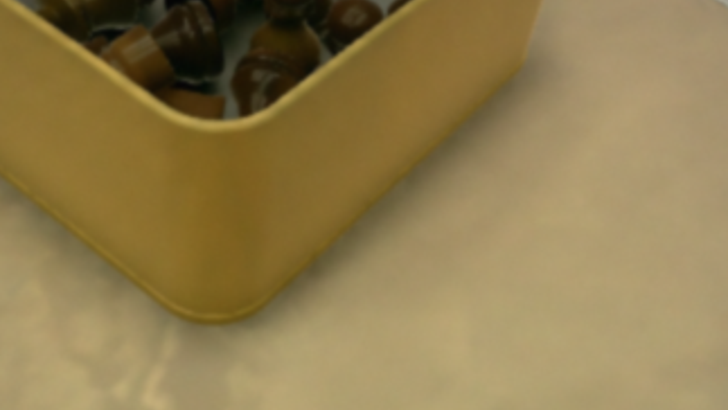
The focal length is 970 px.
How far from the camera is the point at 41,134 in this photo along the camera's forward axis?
6.56 inches

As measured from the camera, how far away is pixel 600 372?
0.180 metres

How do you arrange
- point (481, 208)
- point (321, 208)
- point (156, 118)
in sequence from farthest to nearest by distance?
point (481, 208), point (321, 208), point (156, 118)

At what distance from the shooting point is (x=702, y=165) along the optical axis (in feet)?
0.717

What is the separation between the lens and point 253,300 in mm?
174

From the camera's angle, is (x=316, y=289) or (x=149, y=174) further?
(x=316, y=289)

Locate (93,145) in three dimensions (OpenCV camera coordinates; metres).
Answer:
(-0.044, -0.010, 0.156)

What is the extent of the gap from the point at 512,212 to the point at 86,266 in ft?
0.284

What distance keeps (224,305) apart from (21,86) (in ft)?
0.169

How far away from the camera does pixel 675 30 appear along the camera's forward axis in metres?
0.249

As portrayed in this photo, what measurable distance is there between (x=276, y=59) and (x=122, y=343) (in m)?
0.064

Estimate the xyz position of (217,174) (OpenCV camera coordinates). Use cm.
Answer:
(-2.2, -0.5, 14.4)

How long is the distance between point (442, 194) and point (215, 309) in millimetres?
57

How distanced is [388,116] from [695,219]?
7.4 centimetres

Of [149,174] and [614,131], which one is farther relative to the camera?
[614,131]

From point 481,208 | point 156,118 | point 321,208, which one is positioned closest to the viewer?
point 156,118

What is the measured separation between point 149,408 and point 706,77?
0.155 metres

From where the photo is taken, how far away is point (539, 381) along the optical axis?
17.7 centimetres

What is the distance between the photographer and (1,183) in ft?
0.623

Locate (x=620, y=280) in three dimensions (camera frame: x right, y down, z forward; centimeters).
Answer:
(5.1, 1.5, 19.4)

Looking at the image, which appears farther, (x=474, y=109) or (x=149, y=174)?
(x=474, y=109)

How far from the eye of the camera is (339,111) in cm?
15.8

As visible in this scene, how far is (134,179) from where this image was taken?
0.505 feet
